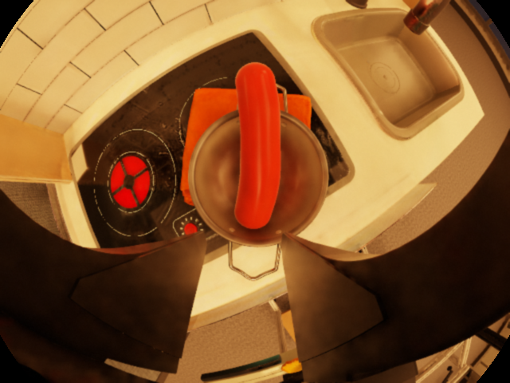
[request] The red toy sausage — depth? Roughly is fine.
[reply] 11 centimeters
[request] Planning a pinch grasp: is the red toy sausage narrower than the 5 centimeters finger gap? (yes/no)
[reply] Yes
